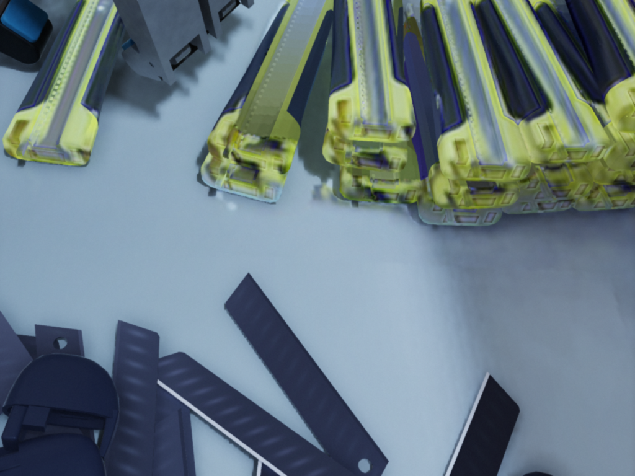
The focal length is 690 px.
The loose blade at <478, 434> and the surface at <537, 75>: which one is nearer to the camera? loose blade at <478, 434>
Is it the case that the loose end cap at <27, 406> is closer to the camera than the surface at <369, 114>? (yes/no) yes
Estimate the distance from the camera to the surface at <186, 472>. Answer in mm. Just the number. 242
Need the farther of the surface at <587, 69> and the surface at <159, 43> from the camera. surface at <587, 69>
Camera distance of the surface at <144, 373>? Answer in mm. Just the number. 259
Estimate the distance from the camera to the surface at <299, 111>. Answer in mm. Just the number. 319
